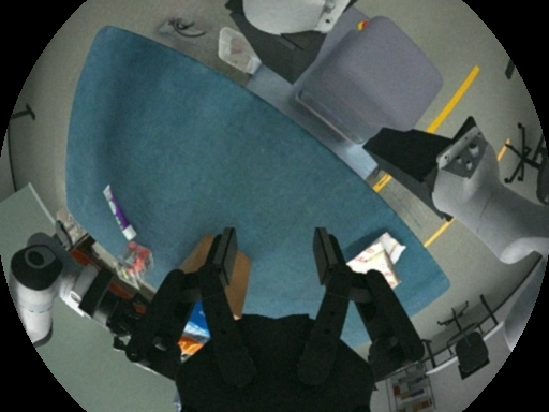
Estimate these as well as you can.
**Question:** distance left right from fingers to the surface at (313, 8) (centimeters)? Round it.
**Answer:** 5 cm right

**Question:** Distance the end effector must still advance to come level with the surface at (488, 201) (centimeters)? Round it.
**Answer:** 4 cm

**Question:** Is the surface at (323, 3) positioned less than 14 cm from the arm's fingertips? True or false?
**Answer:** false

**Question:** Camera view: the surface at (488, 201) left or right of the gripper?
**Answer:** right

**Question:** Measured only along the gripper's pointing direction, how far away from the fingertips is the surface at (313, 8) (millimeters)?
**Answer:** 158 mm

